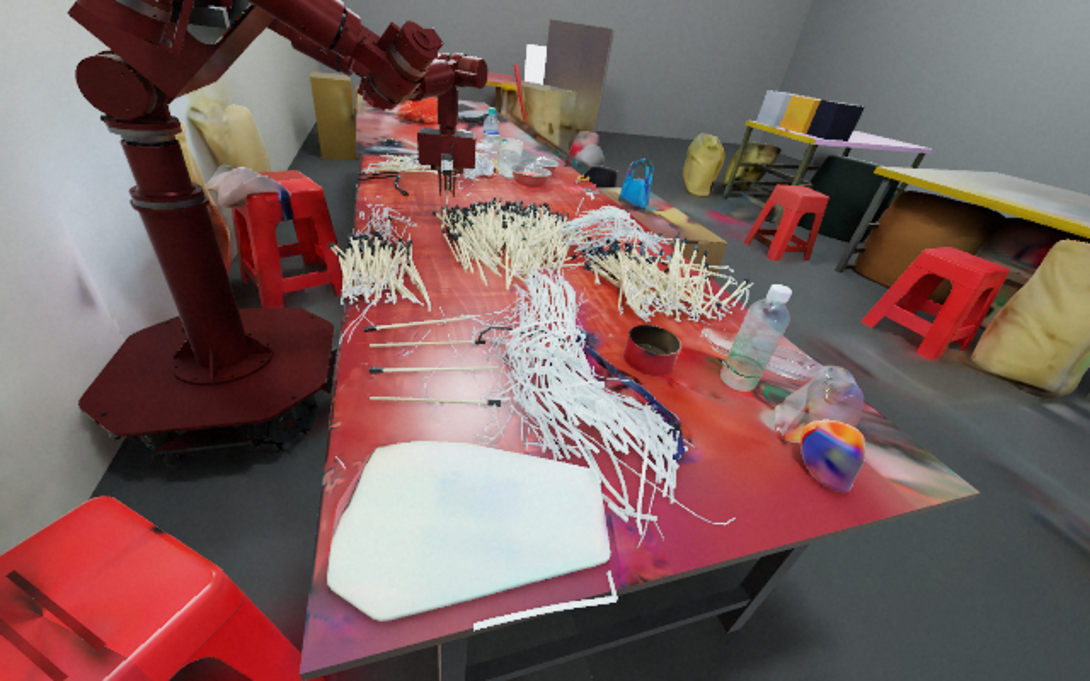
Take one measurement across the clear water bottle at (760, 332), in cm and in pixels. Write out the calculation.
Actual span ≈ 17.1 cm
Edges: (733, 387), (776, 301)
Span in pixels = √((776 - 733)² + (387 - 301)²) = 96 px
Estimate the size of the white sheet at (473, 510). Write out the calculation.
Actual span ≈ 31.9 cm
Edges: (330, 547), (595, 480)
Span in pixels = √((595 - 330)² + (547 - 480)²) = 273 px
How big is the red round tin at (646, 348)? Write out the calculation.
Actual span ≈ 9.7 cm
Edges: (626, 342), (677, 359)
Span in pixels = √((677 - 626)² + (359 - 342)²) = 54 px
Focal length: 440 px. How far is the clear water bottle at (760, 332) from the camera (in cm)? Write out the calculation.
Depth = focal length · actual span / span in pixels = 440 · 17.1 / 96 = 78.4 cm
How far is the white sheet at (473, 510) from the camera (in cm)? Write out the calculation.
Depth = focal length · actual span / span in pixels = 440 · 31.9 / 273 = 51.4 cm
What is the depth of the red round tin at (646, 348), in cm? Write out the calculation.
Depth = focal length · actual span / span in pixels = 440 · 9.7 / 54 = 79.0 cm
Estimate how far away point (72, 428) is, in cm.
110.7
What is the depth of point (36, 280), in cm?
102.7
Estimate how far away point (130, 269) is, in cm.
138.9
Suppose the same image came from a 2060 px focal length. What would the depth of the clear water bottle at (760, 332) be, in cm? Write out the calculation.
Depth = focal length · actual span / span in pixels = 2060 · 17.1 / 96 = 366.9 cm
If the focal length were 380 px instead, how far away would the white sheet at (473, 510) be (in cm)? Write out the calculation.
Depth = focal length · actual span / span in pixels = 380 · 31.9 / 273 = 44.4 cm
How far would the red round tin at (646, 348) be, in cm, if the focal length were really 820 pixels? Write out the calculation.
Depth = focal length · actual span / span in pixels = 820 · 9.7 / 54 = 147.3 cm
